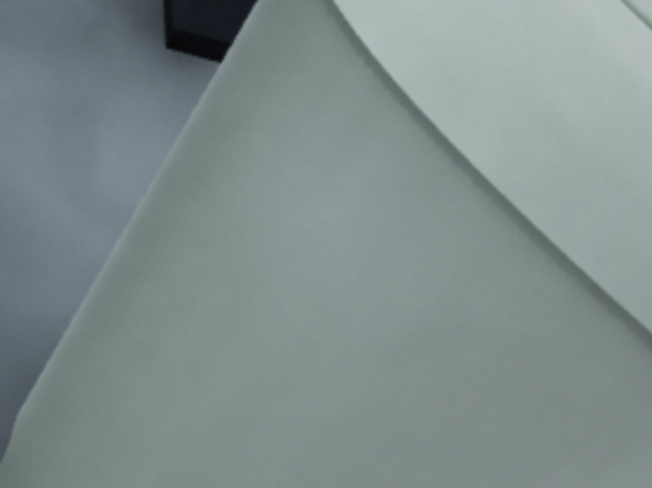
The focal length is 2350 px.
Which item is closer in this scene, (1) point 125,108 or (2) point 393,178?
(2) point 393,178

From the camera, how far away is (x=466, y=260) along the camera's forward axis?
0.69m

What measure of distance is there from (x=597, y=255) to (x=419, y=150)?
64mm

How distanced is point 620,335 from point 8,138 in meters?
0.46

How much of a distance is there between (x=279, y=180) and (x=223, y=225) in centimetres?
3.6

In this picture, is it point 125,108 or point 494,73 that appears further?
point 125,108

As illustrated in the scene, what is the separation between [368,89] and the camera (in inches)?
27.12

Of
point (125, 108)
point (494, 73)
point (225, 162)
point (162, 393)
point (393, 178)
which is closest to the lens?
point (494, 73)

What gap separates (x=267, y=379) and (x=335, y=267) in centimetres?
6.1

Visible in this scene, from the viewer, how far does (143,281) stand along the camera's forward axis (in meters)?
0.80

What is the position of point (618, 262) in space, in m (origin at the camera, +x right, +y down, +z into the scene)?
(0.081, 0.005, 0.652)

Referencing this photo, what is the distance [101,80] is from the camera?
1110 mm

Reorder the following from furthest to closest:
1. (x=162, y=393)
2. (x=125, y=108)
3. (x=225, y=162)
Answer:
(x=125, y=108), (x=162, y=393), (x=225, y=162)

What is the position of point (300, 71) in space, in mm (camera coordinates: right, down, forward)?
(-8, -52, 709)

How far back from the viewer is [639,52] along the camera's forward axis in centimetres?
63.2

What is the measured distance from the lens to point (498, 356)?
0.70 m

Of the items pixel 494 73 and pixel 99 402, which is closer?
pixel 494 73

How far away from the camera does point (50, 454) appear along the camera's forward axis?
879 mm

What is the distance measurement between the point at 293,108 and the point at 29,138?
1.226 ft

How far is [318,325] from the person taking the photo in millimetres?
744

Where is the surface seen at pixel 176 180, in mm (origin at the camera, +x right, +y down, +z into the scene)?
(-50, -21, 781)

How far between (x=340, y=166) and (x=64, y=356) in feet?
0.65

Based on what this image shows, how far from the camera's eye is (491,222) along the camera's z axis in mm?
680
